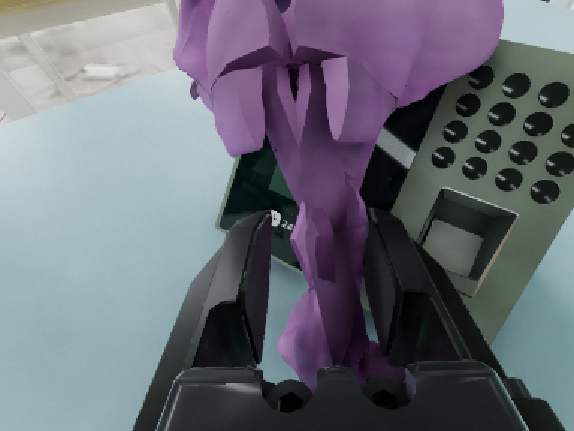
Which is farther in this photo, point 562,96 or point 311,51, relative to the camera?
point 562,96

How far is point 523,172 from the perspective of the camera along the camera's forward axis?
0.340 ft

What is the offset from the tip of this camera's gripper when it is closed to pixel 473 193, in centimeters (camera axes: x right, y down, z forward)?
(6.8, -0.9, 0.2)

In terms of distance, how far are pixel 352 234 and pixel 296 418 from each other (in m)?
0.064

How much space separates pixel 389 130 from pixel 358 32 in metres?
0.064

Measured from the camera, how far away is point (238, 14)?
0.065m

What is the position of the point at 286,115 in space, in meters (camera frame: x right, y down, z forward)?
(0.000, -0.024, 0.068)

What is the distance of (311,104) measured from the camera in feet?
0.221

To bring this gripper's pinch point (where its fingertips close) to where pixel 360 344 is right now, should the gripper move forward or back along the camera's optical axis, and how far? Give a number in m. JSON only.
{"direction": "back", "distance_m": 0.035}

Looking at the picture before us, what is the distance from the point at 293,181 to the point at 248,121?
1.8 cm

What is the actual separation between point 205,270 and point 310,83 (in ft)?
0.178

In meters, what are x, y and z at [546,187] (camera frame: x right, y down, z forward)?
(0.100, -0.011, 0.100)

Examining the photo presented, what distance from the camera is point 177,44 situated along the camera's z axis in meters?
0.124

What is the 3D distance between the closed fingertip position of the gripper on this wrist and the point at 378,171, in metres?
0.042

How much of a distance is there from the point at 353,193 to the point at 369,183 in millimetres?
54

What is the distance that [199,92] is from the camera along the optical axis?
137 mm

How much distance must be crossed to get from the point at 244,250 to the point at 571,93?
131 mm

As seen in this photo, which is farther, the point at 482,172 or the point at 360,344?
the point at 482,172

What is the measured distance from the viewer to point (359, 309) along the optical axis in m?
0.081

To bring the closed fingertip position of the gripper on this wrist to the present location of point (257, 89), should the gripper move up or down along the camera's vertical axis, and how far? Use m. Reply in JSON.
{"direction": "up", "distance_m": 0.030}

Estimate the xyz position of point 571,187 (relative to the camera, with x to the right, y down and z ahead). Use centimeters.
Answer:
(10.8, -1.1, 9.8)

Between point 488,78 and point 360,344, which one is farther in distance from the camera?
point 488,78

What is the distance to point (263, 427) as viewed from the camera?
0.026m

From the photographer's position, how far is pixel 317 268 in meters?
0.071

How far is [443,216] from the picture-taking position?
0.434 ft
